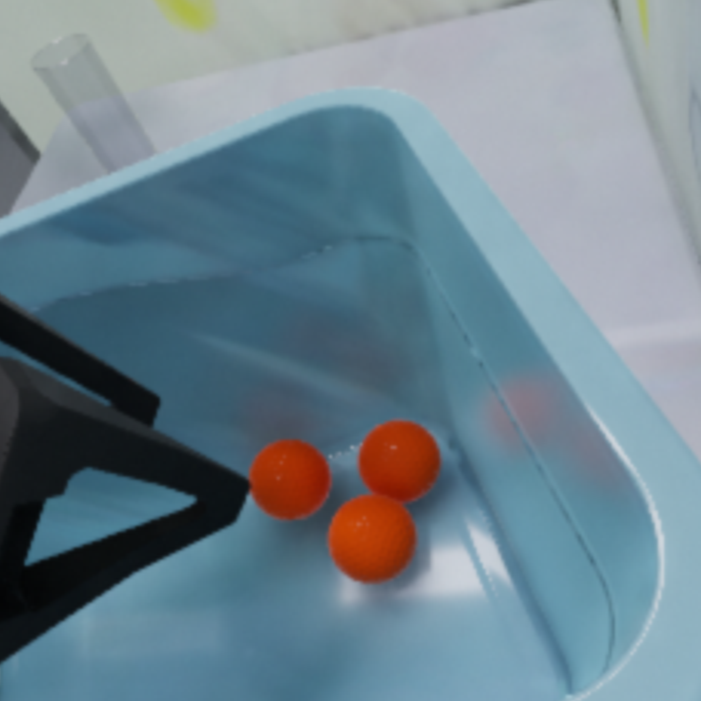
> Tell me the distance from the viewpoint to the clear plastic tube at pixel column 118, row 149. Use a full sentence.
From the look of it, the clear plastic tube at pixel column 118, row 149 is 478 mm from the camera.
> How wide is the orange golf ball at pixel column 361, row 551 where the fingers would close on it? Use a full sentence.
For the orange golf ball at pixel column 361, row 551, the width is 41 mm.
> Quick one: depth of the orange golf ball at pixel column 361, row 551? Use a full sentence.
The range from the camera to the orange golf ball at pixel column 361, row 551 is 275 mm.
